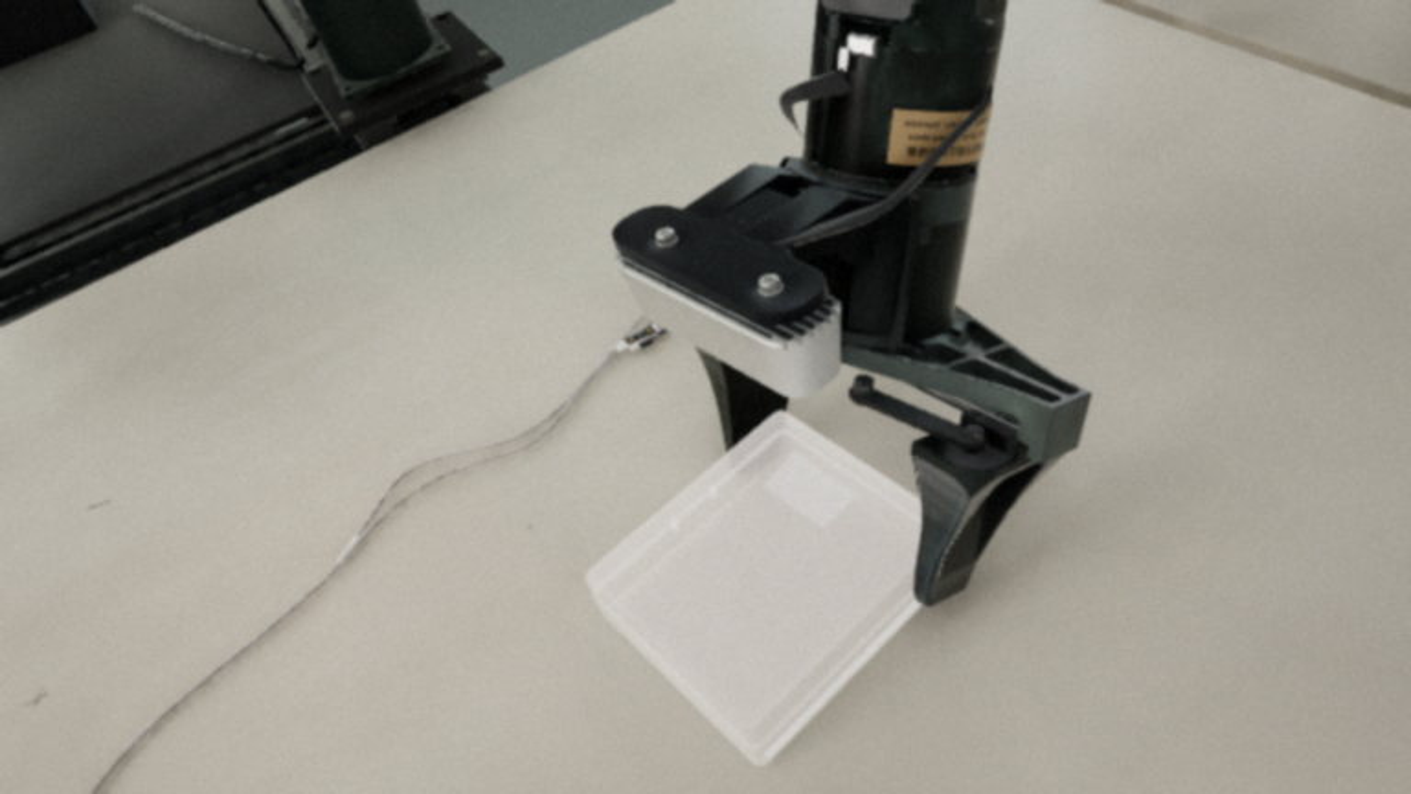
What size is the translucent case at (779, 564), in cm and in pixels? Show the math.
Real size ≈ 10.8 cm
Edge pixels: (666, 678), (874, 470)
Apparent size = sqrt((874 - 666)^2 + (678 - 470)^2) = 294 px
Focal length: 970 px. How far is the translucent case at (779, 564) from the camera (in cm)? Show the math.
Distance from the camera = focal length * real size / apparent size = 970 * 10.8 / 294 = 35.6 cm
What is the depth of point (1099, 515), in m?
0.371
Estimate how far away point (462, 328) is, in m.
0.524
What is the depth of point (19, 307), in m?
0.701
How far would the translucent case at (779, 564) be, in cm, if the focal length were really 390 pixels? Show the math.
Distance from the camera = focal length * real size / apparent size = 390 * 10.8 / 294 = 14.3 cm
